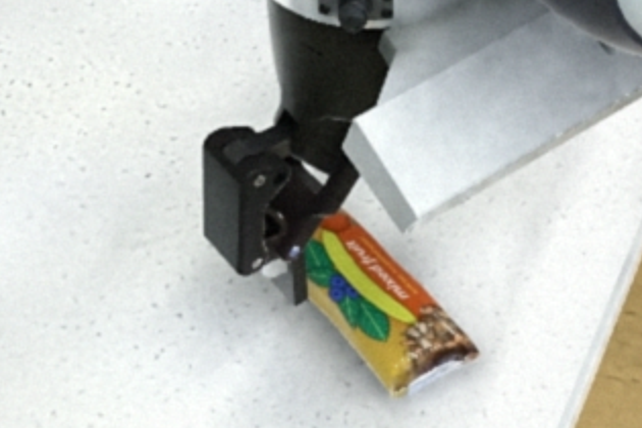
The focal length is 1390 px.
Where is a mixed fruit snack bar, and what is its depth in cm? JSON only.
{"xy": [382, 306], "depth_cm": 63.1}
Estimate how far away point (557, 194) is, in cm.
70.3
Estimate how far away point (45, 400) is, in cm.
63.0
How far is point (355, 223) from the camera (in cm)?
66.5
